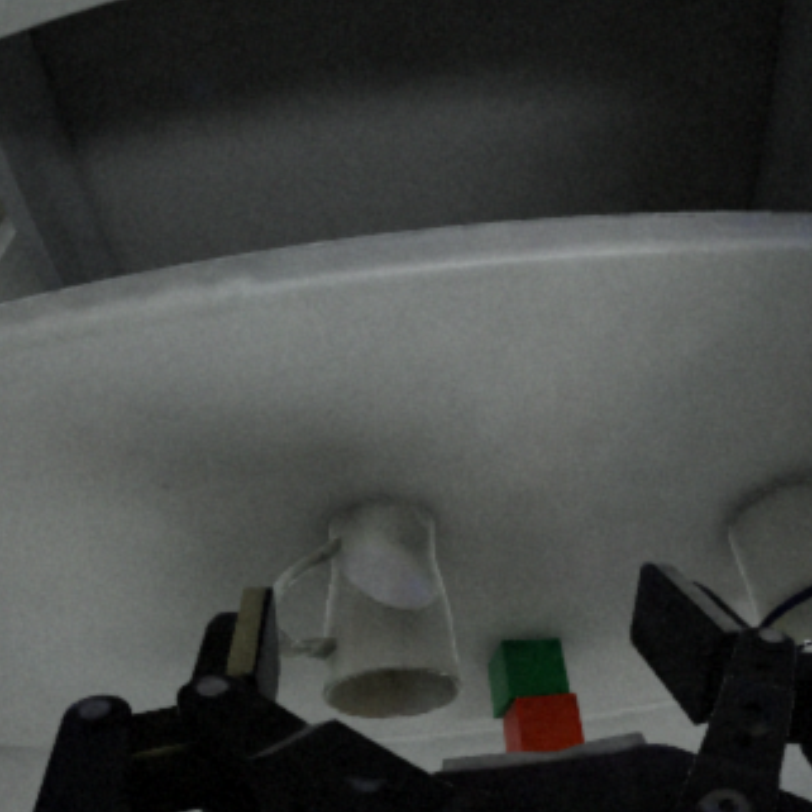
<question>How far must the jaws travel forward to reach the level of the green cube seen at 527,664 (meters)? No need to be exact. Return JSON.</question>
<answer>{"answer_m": 0.29}</answer>
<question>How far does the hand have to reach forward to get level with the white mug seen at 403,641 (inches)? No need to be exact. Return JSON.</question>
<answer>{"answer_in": 5}</answer>
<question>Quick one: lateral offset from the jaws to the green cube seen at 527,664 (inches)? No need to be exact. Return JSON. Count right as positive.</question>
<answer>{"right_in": 5}</answer>
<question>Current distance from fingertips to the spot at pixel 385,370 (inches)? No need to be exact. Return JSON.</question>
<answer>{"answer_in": 6}</answer>
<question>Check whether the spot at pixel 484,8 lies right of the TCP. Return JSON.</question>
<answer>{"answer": true}</answer>
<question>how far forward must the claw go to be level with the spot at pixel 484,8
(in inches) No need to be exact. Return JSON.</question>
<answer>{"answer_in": 10}</answer>
